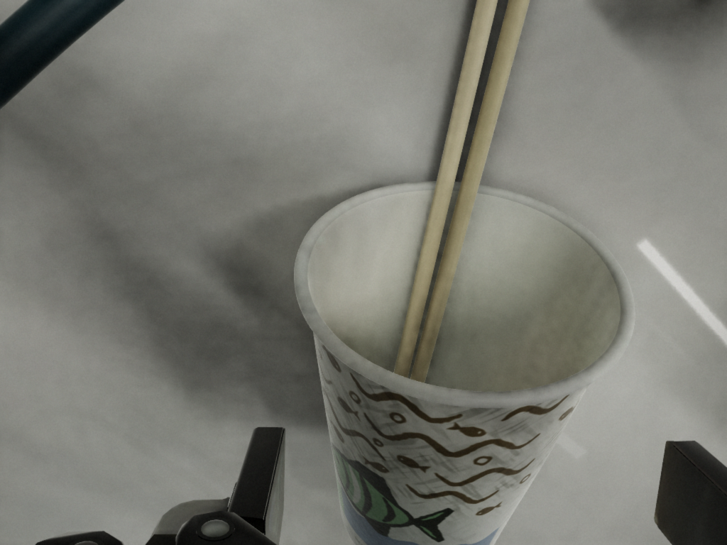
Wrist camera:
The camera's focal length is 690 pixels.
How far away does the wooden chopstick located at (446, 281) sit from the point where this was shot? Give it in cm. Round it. 22
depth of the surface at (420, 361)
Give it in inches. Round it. 9
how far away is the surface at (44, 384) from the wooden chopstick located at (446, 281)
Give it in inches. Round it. 6
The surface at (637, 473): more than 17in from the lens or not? No
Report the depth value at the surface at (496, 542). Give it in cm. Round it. 32
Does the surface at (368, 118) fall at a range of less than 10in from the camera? Yes
